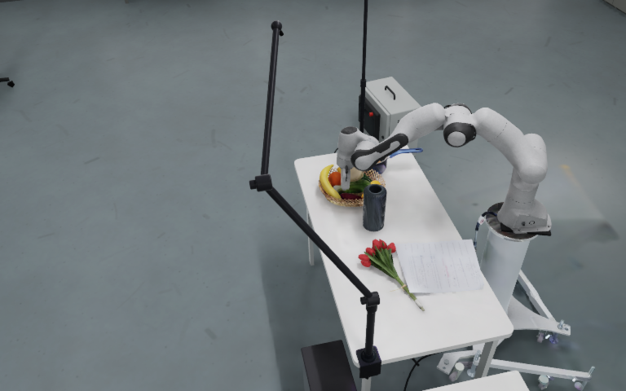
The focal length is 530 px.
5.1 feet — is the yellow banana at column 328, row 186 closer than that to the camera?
No.
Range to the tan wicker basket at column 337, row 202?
Roughly 8.0 feet from the viewpoint.
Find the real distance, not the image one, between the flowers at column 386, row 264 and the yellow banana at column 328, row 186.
I get 1.7 feet.
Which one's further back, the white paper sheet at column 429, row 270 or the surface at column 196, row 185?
The surface at column 196, row 185 sits farther back.
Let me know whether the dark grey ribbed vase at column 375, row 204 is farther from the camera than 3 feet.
Yes.
